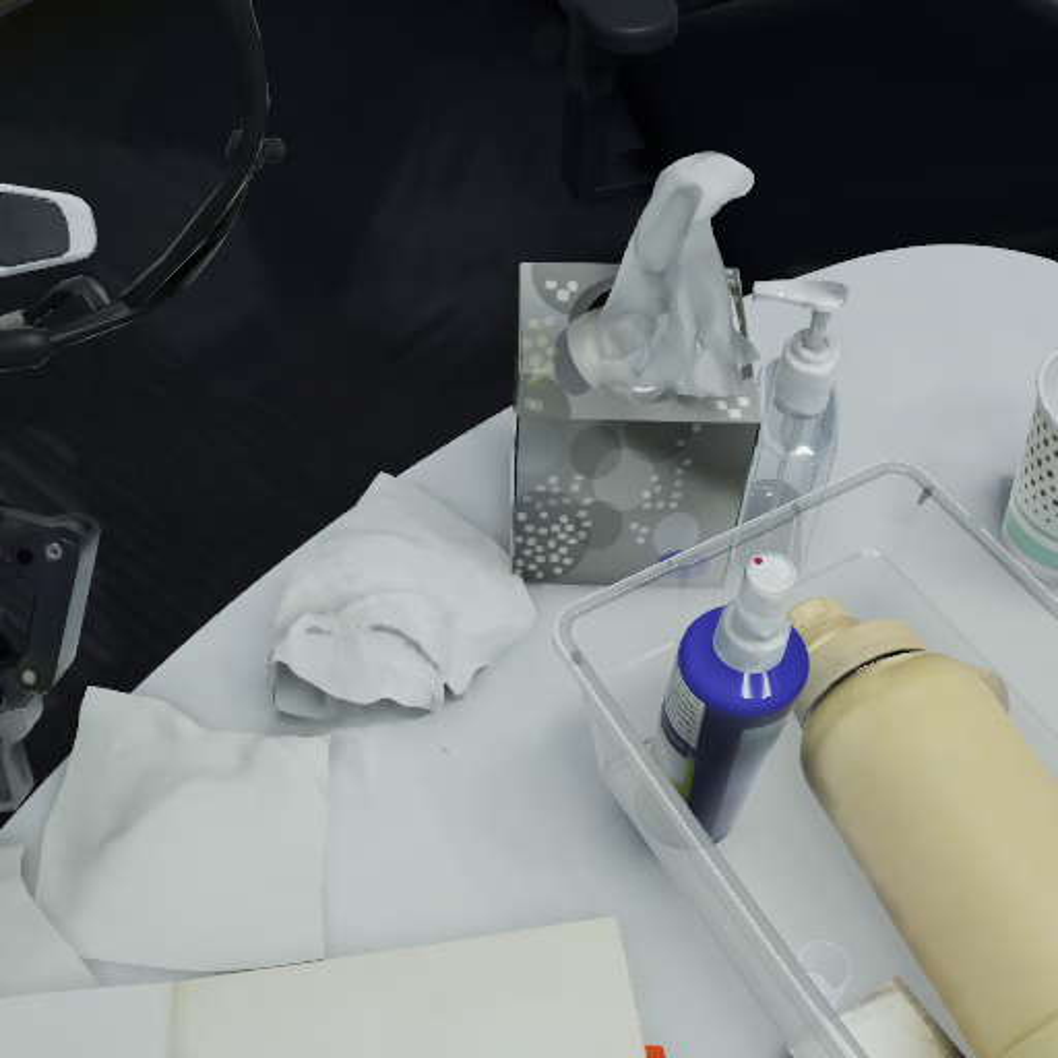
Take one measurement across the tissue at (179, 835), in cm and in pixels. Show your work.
Physical size ≈ 12.8 cm
Endpoints: (49, 816), (322, 857)
Size in the image = √((322 - 49)² + (857 - 816)²) = 276 px
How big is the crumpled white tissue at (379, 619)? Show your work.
Physical size ≈ 10.1 cm
Endpoints: (308, 554), (460, 693)
Size in the image = √((460 - 308)² + (693 - 554)²) = 206 px
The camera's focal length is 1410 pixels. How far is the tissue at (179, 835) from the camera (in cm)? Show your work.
Distance = focal length × physical size / size in the image = 1410 × 12.8 / 276 = 65.4 cm
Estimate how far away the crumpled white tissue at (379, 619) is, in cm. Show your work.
Distance = focal length × physical size / size in the image = 1410 × 10.1 / 206 = 69.1 cm
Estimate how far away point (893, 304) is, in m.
0.901
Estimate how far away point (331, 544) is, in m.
0.689
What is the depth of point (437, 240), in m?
2.059
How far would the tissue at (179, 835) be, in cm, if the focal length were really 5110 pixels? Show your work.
Distance = focal length × physical size / size in the image = 5110 × 12.8 / 276 = 237.0 cm
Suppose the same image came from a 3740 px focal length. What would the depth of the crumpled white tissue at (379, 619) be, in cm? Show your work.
Distance = focal length × physical size / size in the image = 3740 × 10.1 / 206 = 183.4 cm
